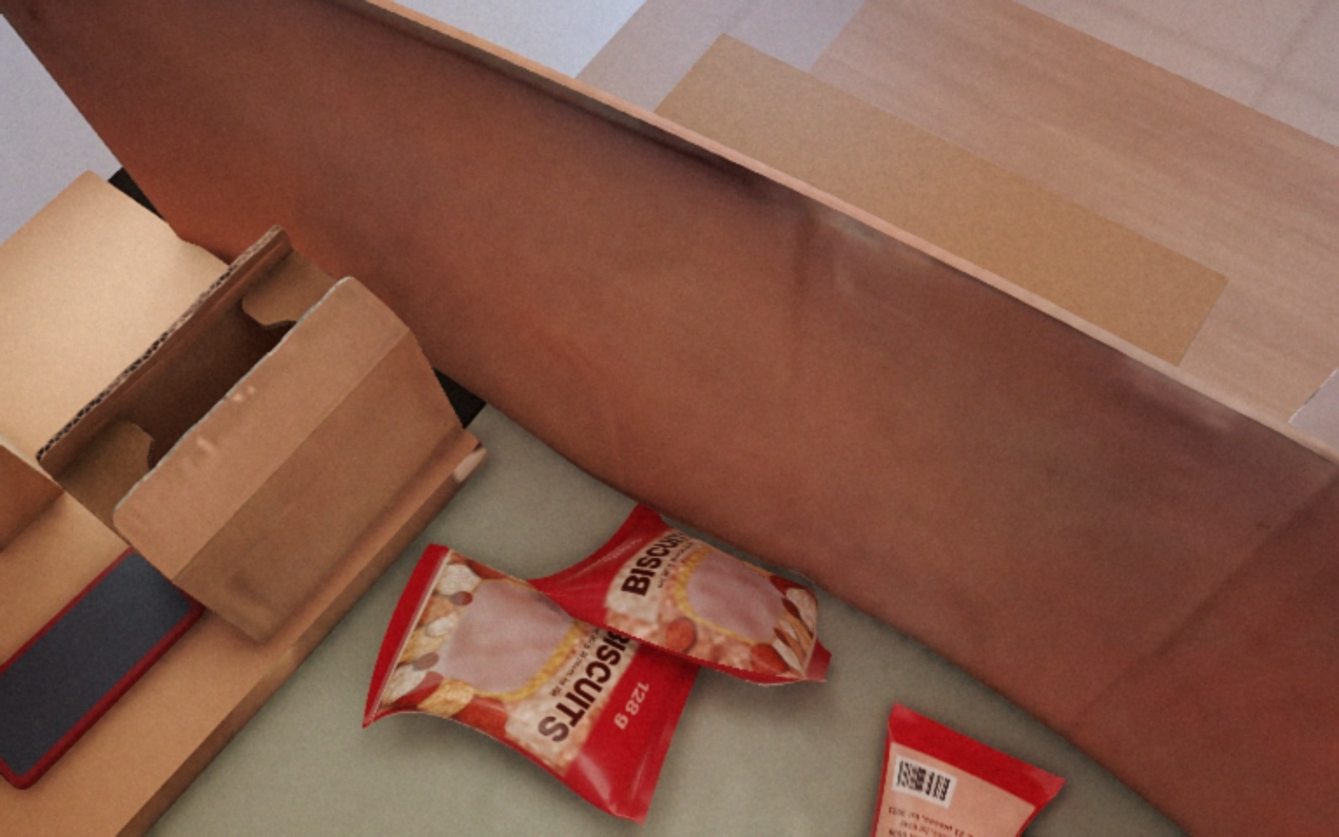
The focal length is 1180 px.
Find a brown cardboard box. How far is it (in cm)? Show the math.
Location: (332, 422)
Endpoints: (143, 557), (376, 298)
Size in the image = sqrt((376 - 143)**2 + (557 - 298)**2) = 348 px
True size ~ 19.9 cm
Depth = focal length * true size / size in the image = 1180 * 19.9 / 348 = 67.5 cm
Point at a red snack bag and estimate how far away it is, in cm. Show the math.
Location: (555, 693)
Endpoints: (387, 630), (672, 736)
Size in the image = sqrt((672 - 387)**2 + (736 - 630)**2) = 304 px
True size ~ 20.2 cm
Depth = focal length * true size / size in the image = 1180 * 20.2 / 304 = 78.4 cm
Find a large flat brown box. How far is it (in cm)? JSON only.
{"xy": [124, 778], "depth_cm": 77.3}
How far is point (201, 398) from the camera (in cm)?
78.2
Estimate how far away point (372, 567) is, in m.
0.832
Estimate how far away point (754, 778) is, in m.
0.776
